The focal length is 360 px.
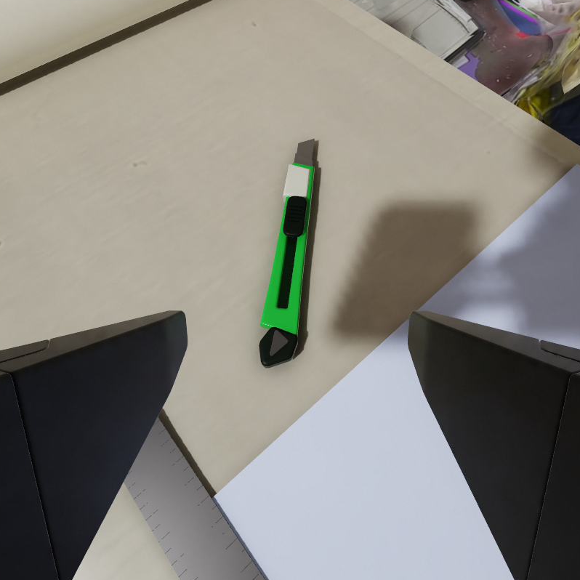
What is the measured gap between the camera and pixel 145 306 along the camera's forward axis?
7.88 inches

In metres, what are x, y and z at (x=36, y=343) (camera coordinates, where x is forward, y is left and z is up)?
(0.061, 0.042, -0.009)

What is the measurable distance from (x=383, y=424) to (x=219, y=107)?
237mm

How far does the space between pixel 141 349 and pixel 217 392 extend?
0.372ft

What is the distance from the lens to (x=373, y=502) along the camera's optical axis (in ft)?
0.516

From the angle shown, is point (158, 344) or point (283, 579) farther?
point (283, 579)

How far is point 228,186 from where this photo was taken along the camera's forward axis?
0.761 ft

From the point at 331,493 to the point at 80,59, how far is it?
13.97 inches

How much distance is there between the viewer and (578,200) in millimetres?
215

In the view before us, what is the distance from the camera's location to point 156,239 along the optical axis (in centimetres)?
21.7

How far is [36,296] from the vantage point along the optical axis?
20.5 centimetres

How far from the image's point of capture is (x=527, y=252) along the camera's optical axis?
0.203 m

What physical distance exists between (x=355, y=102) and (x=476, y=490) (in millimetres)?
261

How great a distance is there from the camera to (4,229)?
0.225 metres

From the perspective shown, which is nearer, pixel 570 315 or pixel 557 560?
pixel 557 560

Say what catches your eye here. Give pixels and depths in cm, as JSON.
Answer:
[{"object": "green craft knife", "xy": [301, 184], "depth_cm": 21.9}]

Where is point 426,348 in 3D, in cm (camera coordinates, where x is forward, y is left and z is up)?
(8.2, -3.2, -1.3)

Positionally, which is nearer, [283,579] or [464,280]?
[283,579]
